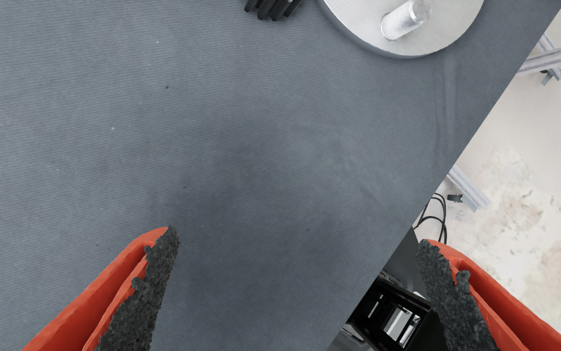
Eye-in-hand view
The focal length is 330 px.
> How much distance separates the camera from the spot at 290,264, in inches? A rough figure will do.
8 inches
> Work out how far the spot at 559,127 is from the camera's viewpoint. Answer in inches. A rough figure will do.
62 inches
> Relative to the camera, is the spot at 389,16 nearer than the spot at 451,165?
yes
